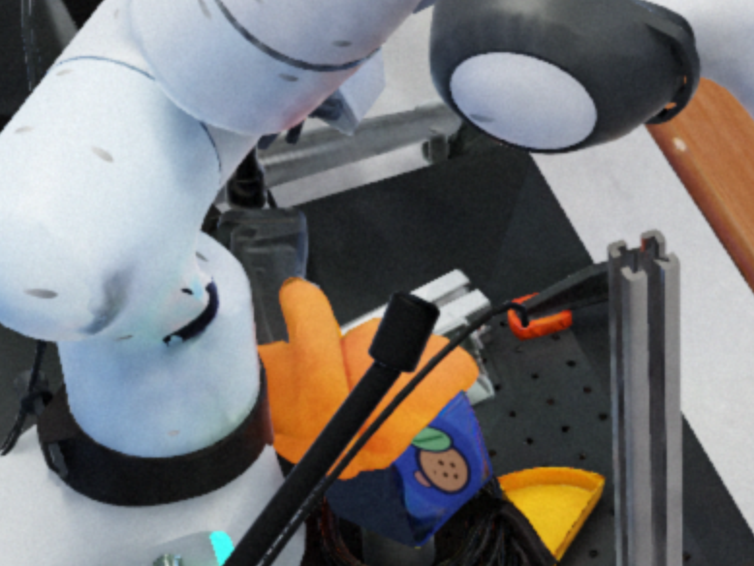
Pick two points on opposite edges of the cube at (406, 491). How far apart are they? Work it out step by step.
Real size ≈ 8.9 cm
Edges: (360, 526), (482, 437)
Size in pixels = √((482 - 360)² + (526 - 437)²) = 151 px
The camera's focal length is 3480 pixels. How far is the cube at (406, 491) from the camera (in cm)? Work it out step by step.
Distance = focal length · real size / size in pixels = 3480 · 8.9 / 151 = 205.1 cm
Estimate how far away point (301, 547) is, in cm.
206.7
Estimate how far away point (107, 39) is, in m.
1.808
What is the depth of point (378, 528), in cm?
204.0
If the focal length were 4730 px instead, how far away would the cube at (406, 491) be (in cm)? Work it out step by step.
Distance = focal length · real size / size in pixels = 4730 · 8.9 / 151 = 278.8 cm
